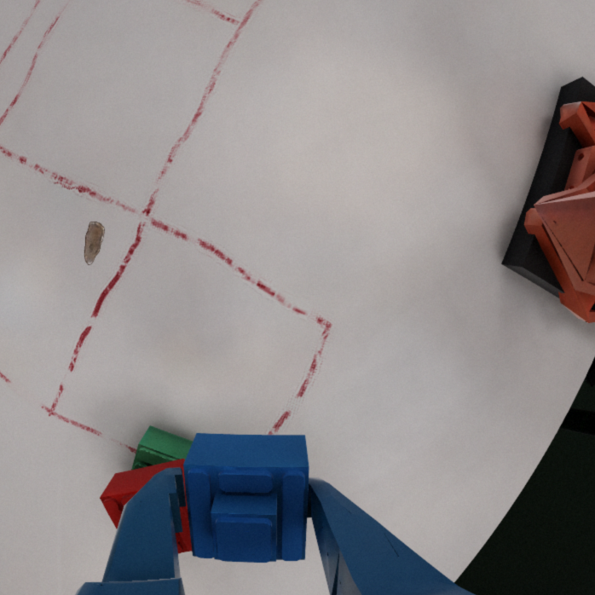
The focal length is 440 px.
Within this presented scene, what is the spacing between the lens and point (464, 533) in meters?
0.209

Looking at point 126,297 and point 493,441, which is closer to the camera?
point 126,297

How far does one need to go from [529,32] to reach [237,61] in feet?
0.487

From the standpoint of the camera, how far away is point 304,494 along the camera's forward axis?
0.106 m

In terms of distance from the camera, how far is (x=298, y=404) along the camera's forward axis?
19.2 centimetres

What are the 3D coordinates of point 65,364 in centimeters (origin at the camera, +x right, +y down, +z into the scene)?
(-10.8, 3.2, 18.4)

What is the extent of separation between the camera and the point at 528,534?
1.089 m

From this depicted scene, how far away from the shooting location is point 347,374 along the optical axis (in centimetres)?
19.2

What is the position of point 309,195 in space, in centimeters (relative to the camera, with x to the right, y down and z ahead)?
(0.5, -4.2, 18.0)

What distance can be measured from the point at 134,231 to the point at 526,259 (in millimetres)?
168

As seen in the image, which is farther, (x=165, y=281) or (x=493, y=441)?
(x=493, y=441)

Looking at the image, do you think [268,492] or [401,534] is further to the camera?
[401,534]

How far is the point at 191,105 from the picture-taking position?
0.171 m

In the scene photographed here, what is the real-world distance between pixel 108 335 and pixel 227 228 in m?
0.071

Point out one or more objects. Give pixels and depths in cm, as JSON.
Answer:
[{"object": "blue block", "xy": [239, 482], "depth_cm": 10.3}]

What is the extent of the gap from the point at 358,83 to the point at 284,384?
135 millimetres

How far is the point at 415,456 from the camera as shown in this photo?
0.655 ft

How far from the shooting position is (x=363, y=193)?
181 millimetres
